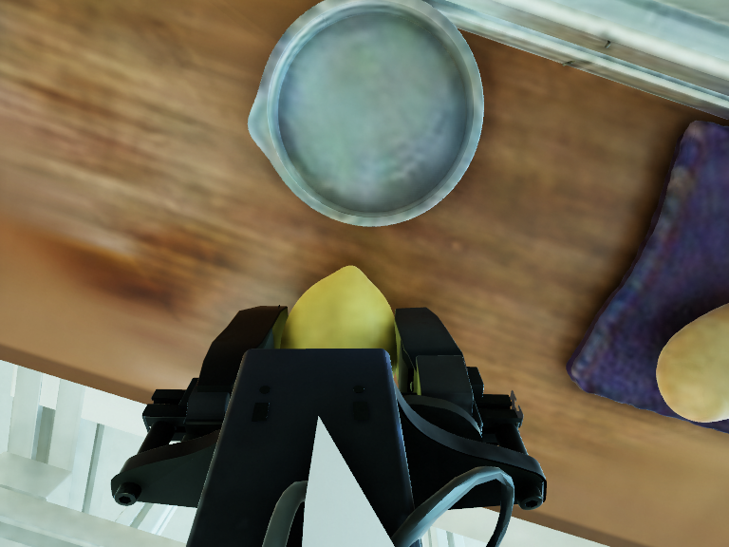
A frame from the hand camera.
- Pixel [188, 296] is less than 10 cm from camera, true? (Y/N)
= N
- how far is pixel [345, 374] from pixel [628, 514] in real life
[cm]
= 19.6
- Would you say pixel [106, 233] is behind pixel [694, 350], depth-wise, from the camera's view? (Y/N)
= Y
